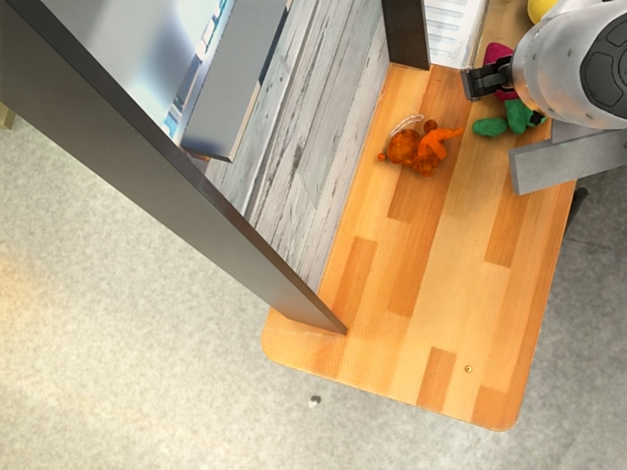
1. Which is farther from the spot the photo was taken from, the orange toy located at x=432, y=145 or the surface at x=362, y=2?
orange toy located at x=432, y=145
2. Would you say the surface at x=104, y=165 or the surface at x=517, y=3 is farther from the camera?
surface at x=517, y=3
3. I need the actual distance from the surface at x=104, y=165 to the orange toy located at x=432, y=145, not the on-screen one. Report lengths in m. Leave out the unit.
0.519
4. How far is the surface at x=491, y=457 from where the picture was taken, in m? Leave out the unit.
1.316
